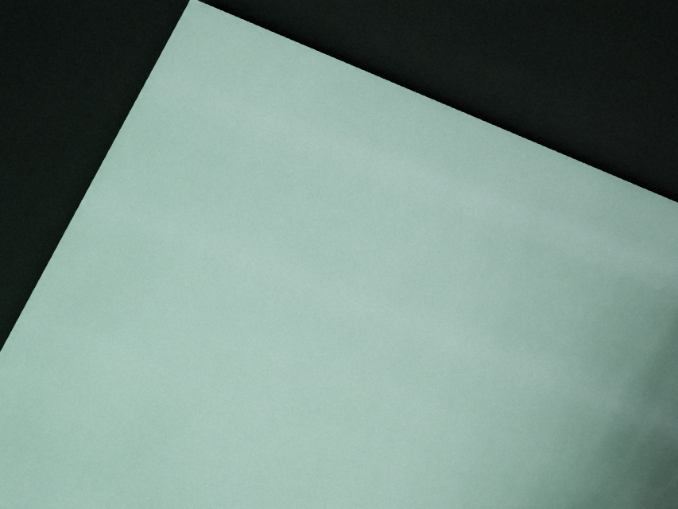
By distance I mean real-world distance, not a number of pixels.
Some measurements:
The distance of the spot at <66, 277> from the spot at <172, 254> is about 24 millimeters.
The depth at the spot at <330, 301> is 191 millimeters.
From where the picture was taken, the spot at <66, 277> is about 191 millimeters away.
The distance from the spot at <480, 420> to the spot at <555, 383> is 18 millimeters.
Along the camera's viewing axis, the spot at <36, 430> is 184 millimeters out.
